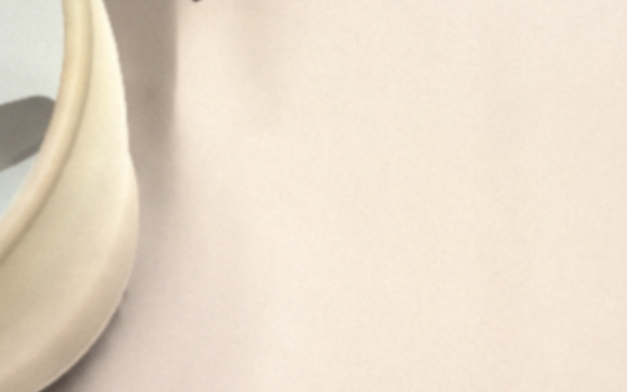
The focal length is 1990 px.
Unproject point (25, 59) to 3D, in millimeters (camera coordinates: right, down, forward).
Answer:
(-50, -24, 345)

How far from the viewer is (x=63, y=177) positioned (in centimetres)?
27.5

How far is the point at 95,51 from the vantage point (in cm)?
28.2

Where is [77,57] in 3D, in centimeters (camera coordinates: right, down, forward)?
(-3.3, -1.9, 27.7)

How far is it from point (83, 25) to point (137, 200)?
0.062m

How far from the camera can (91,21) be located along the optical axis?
28.1 cm

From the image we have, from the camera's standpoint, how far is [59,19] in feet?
1.057

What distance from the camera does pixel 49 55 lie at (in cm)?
33.6

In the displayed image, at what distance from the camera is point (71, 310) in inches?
12.13

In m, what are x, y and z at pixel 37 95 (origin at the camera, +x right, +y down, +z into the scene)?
(-0.049, -0.018, 0.349)

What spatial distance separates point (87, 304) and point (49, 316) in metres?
0.020

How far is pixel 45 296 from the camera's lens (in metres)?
0.288

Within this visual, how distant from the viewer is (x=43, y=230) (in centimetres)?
27.5

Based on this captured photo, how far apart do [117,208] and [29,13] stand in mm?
44

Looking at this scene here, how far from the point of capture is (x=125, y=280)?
1.091 feet

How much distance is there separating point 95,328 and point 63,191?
0.186ft
